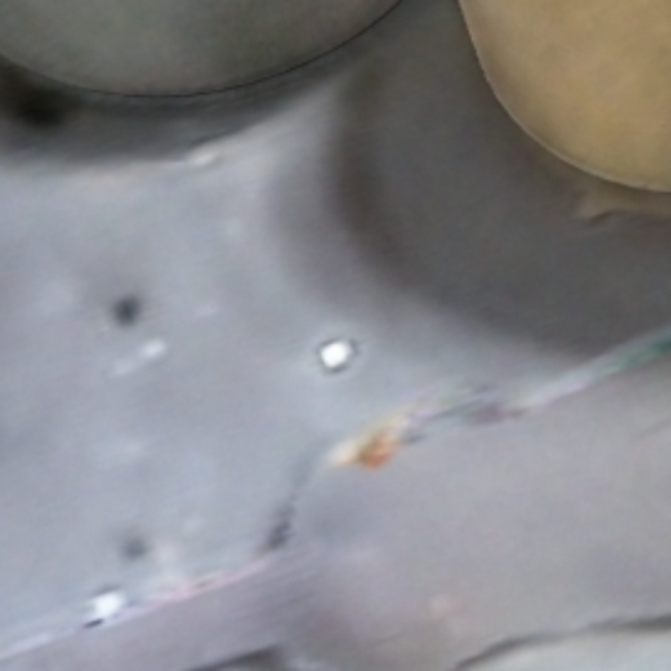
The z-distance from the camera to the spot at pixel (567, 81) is 32.8 centimeters.
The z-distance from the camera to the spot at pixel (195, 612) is 31.9 centimeters.
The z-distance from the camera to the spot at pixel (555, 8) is 31.6 centimeters.
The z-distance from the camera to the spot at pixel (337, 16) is 35.5 centimeters.
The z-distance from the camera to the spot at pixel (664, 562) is 31.7 centimeters.
